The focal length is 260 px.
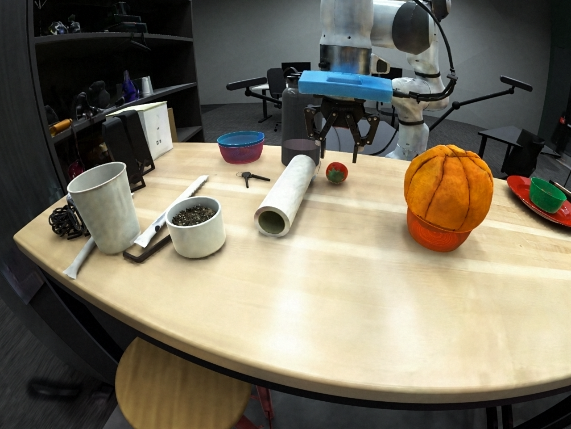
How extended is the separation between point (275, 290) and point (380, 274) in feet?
0.44

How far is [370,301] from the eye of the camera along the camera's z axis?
10.75 inches

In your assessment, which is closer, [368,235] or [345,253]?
[345,253]

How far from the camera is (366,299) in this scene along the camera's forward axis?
277mm

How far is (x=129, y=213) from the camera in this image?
0.34 meters

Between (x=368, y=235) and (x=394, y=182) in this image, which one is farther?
(x=394, y=182)

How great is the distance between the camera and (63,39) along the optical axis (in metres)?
0.55

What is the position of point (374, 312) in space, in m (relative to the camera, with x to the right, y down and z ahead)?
(0.099, 0.108, 0.260)

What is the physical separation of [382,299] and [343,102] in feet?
1.01

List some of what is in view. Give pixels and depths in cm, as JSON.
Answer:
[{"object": "tall cup", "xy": [105, 202], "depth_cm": 29.2}, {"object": "white cardboard roll", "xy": [286, 193], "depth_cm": 38.1}, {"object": "orange bowl", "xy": [433, 237], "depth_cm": 31.9}, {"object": "small red toy strawberry", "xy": [333, 175], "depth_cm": 49.8}, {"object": "dark speaker", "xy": [117, 136], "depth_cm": 43.8}, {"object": "white plant pot", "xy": [183, 224], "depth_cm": 33.5}]

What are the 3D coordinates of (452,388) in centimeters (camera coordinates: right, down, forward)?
(15.9, 16.6, 17.1)

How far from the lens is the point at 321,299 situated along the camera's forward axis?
28.0 cm

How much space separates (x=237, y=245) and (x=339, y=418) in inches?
39.73

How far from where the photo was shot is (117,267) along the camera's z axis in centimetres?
31.6

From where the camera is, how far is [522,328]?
203 millimetres

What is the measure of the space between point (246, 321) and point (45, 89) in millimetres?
1520

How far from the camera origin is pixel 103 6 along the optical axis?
1010 millimetres

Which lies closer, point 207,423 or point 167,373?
point 207,423
